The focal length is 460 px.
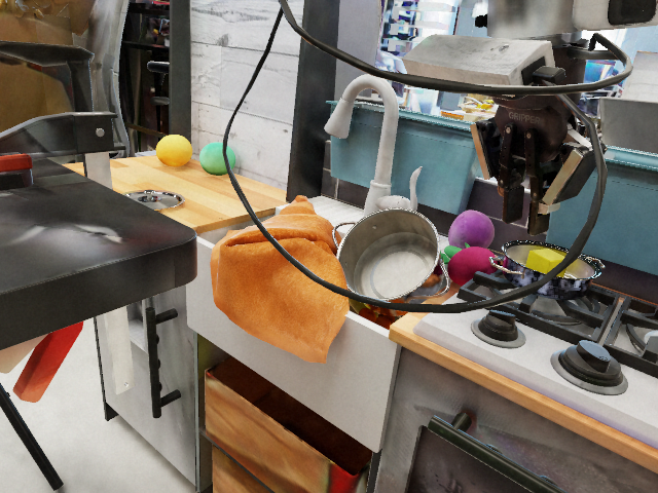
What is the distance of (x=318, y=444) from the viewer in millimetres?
761

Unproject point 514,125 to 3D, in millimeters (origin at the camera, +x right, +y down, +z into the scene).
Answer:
(171, -111, 417)

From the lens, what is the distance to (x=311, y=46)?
2.307 feet

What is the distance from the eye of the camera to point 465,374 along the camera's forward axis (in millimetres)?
406

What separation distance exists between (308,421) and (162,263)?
2.073ft

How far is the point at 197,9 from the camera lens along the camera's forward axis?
883 millimetres

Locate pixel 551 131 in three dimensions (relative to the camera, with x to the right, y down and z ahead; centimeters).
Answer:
(19.0, -9.8, 38.5)

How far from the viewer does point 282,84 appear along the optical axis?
79.4 cm

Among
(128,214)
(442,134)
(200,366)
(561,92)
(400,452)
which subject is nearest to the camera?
(561,92)

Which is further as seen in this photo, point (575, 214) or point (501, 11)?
point (575, 214)

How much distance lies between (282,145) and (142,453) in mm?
706

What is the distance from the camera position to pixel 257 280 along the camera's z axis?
535 mm

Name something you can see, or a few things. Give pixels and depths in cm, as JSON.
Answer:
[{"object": "purple toy", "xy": [473, 232], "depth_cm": 59.8}, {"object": "stove knob", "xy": [597, 370], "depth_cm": 36.2}]

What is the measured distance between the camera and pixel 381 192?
0.659 metres

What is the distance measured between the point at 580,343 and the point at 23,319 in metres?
0.395

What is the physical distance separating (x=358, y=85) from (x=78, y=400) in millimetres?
979

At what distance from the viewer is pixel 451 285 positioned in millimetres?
549

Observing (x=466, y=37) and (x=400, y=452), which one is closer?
(x=466, y=37)
